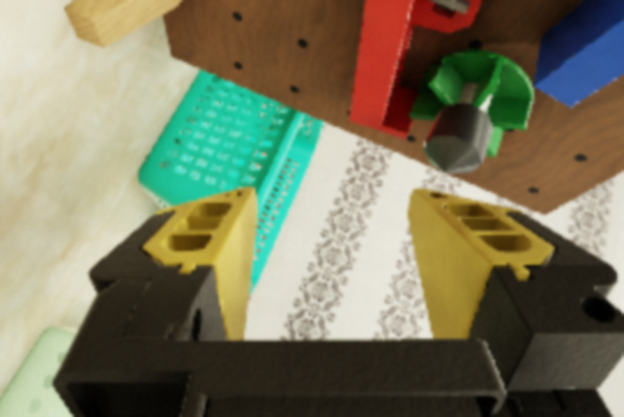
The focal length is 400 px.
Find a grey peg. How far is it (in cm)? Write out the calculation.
Location: (466, 153)
Edges: (445, 172), (473, 106)
Size in the image = sqrt((473 - 445)**2 + (172 - 106)**2) = 72 px
Real size ~ 3.2 cm
Depth = focal length * real size / size in the image = 400 * 3.2 / 72 = 17.8 cm
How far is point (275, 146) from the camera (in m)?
0.31
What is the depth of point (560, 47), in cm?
14.9
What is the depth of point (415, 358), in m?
0.06
